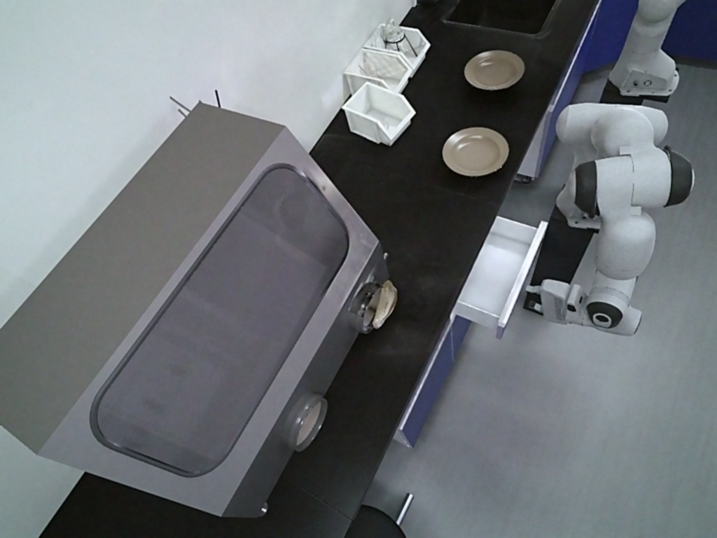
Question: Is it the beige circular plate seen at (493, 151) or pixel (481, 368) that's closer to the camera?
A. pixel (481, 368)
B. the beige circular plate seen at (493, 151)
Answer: B.

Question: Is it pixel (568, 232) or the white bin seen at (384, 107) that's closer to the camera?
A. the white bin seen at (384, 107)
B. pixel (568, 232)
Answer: B.

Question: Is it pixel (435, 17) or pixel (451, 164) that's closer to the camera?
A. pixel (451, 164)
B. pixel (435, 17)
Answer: A.

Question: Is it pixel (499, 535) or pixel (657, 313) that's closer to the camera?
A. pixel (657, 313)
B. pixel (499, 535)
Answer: B.

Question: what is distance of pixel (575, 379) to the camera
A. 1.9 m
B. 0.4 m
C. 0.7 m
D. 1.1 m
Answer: A.

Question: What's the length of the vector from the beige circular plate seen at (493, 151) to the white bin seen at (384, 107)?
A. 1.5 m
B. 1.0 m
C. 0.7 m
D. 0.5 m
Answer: D.

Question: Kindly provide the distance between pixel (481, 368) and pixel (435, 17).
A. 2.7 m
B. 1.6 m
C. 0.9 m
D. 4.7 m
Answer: B.

